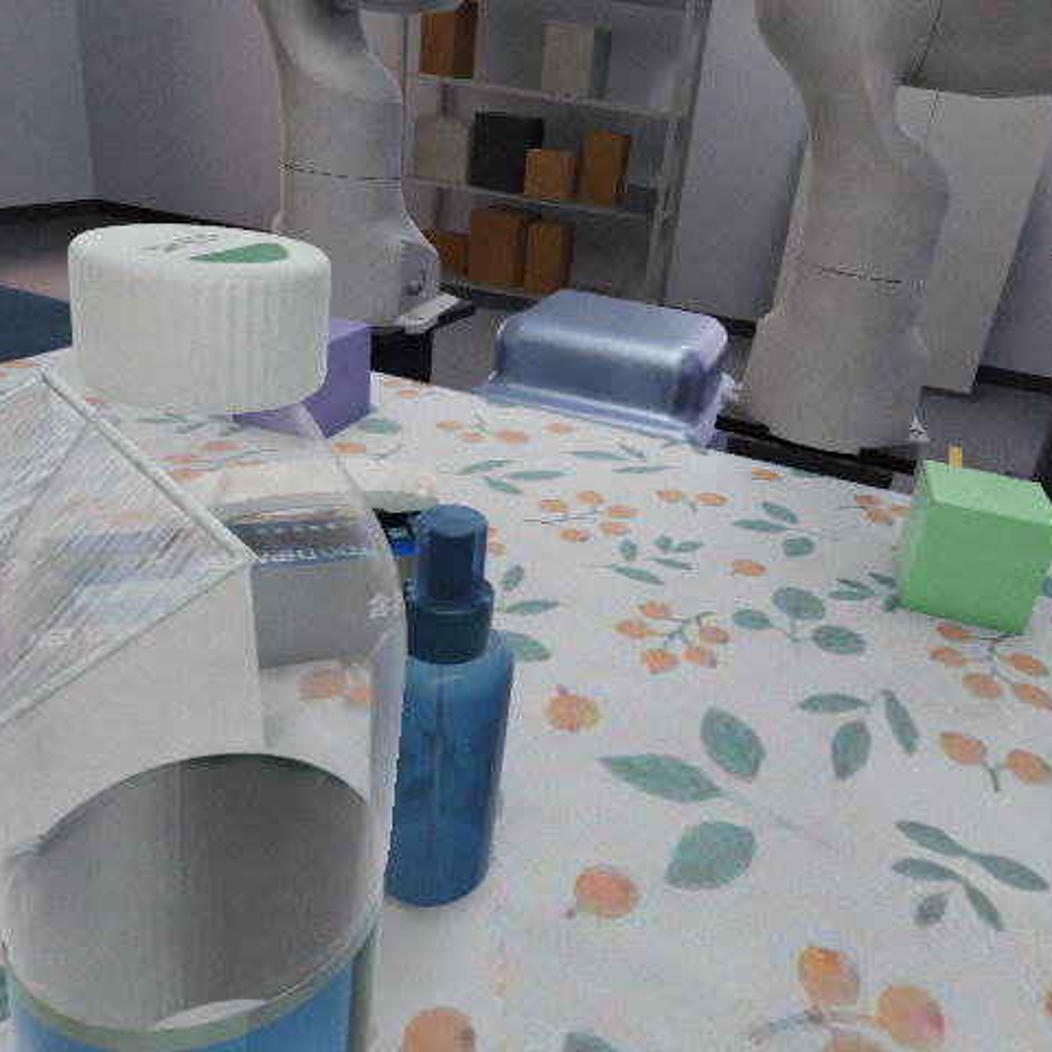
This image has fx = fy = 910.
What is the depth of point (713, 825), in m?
0.353
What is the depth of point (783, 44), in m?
0.673
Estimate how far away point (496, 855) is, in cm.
32.4
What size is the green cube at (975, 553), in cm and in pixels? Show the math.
True size ~ 9.5 cm
Opposite edges: (960, 621), (994, 473)
Size in the image = sqrt((994 - 960)**2 + (621 - 473)**2) = 152 px
